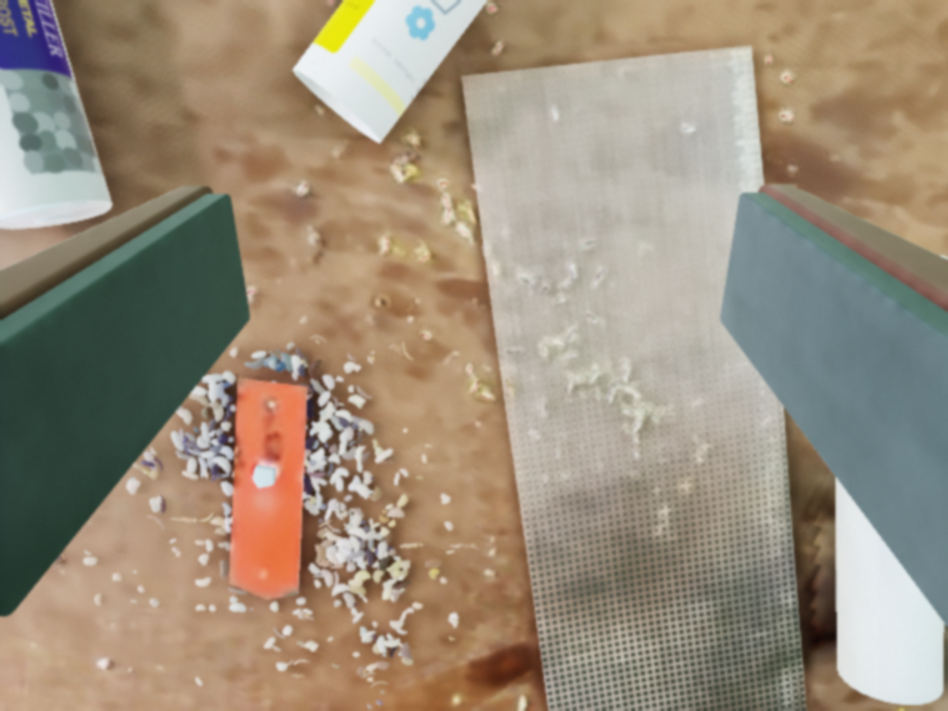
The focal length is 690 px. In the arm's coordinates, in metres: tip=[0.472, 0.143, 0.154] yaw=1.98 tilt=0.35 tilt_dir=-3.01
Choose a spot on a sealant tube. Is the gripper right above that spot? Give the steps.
Sealant tube: at (387, 59)
Spot straight below the gripper: (443, 260)
Gap right in the picture ≈ -0.024 m
Gap up in the picture ≈ 0.081 m
Picture right, in the arm's axes = (cos(yaw), sin(yaw)) = (cos(1.98), sin(1.98)) = (-0.398, 0.917)
Picture up, in the arm's axes = (-sin(yaw), cos(yaw)) = (-0.917, -0.398)
Move = gap right × picture right + gap up × picture up = -0.024 × (-0.398, 0.917) + 0.081 × (-0.917, -0.398) = (-0.065, -0.054) m
Goal = tip + move = (0.472, 0.143) + (-0.065, -0.054) = (0.407, 0.089) m
Distance to move = √((-0.065)² + (-0.054)²) = 0.085 m
Lined up (within 0.02 m)? 0.085 ≥ 0.02, so no
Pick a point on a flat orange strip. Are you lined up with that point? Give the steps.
Flat orange strip: at (256, 533)
Spot straight below the gripper: (443, 260)
Gap right in the picture ≈ -0.093 m
Gap up in the picture ≈ -0.134 m
Picture right, in the arm's axes = (cos(yaw), sin(yaw)) = (cos(1.98), sin(1.98)) = (-0.398, 0.917)
Picture up, in the arm's axes = (-sin(yaw), cos(yaw)) = (-0.917, -0.398)
Move = gap right × picture right + gap up × picture up = -0.093 × (-0.398, 0.917) + (-0.134) × (-0.917, -0.398) = (0.160, -0.032) m
Goal = tip + move = (0.472, 0.143) + (0.160, -0.032) = (0.632, 0.111) m
Distance to move = √(0.160² + (-0.032)²) = 0.163 m
Lined up (within 0.02 m)? 0.163 ≥ 0.02, so no
